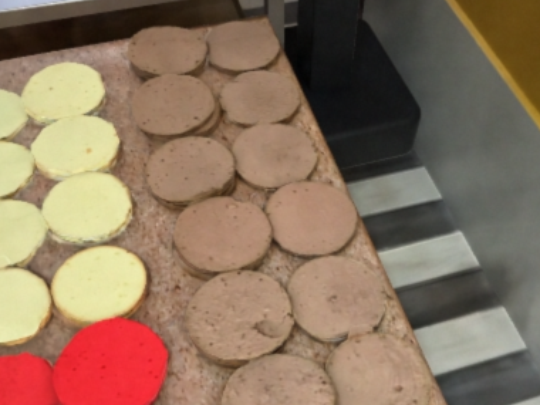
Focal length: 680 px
Input: Compare the depth of the point at (x=103, y=184) and the point at (x=400, y=7); which is closer to the camera?
(1) the point at (x=103, y=184)
(2) the point at (x=400, y=7)
Output: 1
Input: Tell me how far into the scene the point at (x=165, y=172) sits, measured from the camera.
(1) 4.1 feet
(2) 6.0 feet
Output: 1
Input: Would you say the point at (x=314, y=103) sits under 4 feet away from the camera?
(1) No
(2) Yes
Output: 1
